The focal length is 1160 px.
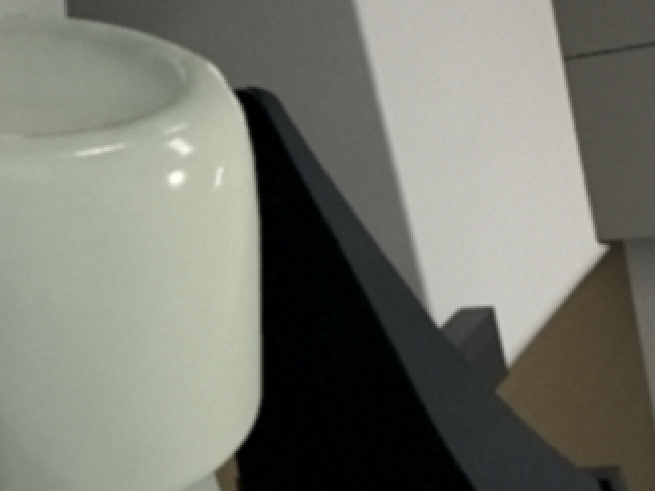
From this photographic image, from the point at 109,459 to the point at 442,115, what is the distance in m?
1.156

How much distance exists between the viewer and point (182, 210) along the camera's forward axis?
11.2 centimetres

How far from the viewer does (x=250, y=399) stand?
13.3 cm

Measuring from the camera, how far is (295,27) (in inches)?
45.71

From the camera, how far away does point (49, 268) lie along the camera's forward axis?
0.346ft

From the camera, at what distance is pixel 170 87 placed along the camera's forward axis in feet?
0.415

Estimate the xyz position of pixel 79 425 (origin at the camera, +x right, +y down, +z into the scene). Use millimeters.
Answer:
(-24, 18, 112)

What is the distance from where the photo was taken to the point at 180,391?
11.8 cm

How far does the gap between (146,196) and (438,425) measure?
0.054 meters

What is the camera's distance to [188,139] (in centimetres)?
11.3

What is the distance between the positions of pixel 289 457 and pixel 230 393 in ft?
0.117

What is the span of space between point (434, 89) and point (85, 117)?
114.1 centimetres

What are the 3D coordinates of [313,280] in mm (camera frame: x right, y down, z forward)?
(-2, 4, 145)

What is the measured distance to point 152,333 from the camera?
0.371ft

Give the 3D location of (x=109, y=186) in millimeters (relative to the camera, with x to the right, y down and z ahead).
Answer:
(-20, -5, 107)

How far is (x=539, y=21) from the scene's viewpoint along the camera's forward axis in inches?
58.96
